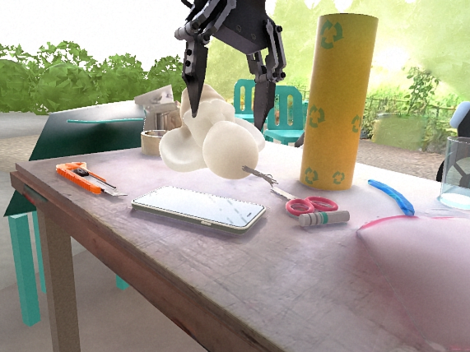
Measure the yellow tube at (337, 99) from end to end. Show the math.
Actual span ≈ 26.6 cm
Edges: (326, 189), (349, 13)
Span in pixels = √((349 − 326)² + (189 − 13)²) = 177 px
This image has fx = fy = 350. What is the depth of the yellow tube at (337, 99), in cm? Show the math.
Depth = focal length × actual span / span in pixels = 350 × 26.6 / 177 = 52.6 cm
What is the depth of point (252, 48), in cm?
35.1
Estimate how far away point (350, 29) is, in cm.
49.8
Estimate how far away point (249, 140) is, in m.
0.285
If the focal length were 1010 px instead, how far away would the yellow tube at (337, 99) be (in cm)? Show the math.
Depth = focal length × actual span / span in pixels = 1010 × 26.6 / 177 = 151.8 cm
